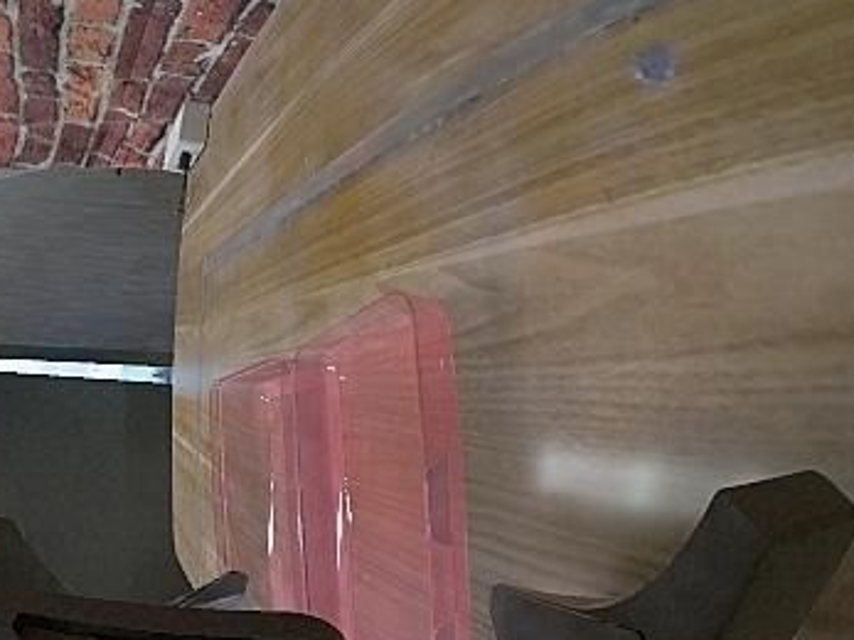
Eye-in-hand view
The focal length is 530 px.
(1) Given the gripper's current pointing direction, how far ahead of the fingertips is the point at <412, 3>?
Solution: 8.2 in
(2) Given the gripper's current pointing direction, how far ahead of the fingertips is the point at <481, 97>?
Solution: 5.1 in
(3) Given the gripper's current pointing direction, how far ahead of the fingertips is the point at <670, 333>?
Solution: 0.7 in
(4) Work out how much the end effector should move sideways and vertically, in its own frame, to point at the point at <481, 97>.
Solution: 2.0 in to the right; 5.9 in up
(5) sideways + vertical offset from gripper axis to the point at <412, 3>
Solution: 1.1 in to the right; 8.4 in up
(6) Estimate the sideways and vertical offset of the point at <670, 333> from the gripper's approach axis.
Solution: 3.4 in to the right; 3.2 in up
